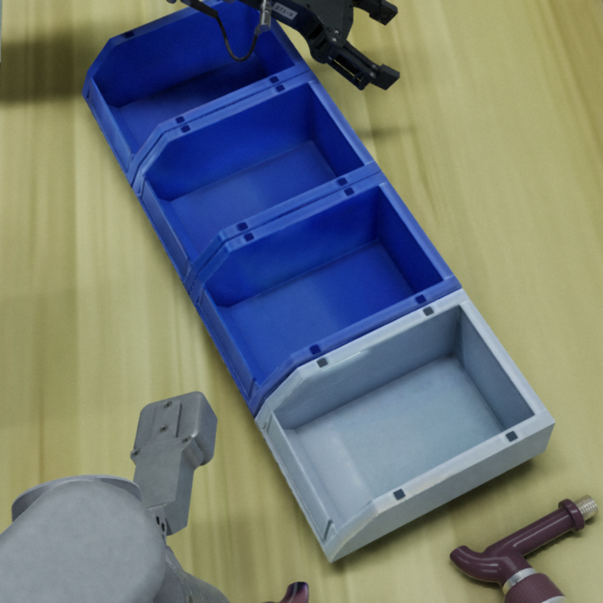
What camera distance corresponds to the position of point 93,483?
0.434 meters

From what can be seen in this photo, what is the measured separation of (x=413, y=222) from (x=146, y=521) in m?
0.436

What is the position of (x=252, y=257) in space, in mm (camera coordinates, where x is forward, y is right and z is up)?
(830, -39, 35)

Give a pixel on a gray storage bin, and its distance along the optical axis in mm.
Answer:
(431, 425), 809 mm

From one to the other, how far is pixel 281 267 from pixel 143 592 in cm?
47.1

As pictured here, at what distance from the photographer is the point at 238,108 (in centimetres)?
88.2

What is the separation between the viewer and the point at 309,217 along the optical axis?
824 millimetres

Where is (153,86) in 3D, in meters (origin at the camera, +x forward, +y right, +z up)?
(0.989, -0.139, 0.202)

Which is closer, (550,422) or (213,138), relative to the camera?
(550,422)

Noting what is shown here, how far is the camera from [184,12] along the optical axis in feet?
3.094

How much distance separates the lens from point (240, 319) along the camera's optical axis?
0.867 m

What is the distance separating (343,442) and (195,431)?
8.92 inches

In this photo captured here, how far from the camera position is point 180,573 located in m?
0.509

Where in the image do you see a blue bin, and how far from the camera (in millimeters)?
(315,290), 876 millimeters

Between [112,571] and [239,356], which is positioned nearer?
[112,571]

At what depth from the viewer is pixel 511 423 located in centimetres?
78.0

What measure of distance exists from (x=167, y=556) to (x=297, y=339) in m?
0.356

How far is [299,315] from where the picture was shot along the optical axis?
0.865 m

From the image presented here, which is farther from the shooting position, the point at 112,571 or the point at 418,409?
the point at 418,409

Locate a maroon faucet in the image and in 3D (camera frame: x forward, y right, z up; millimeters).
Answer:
[488, 564], at (733, 131, -184)
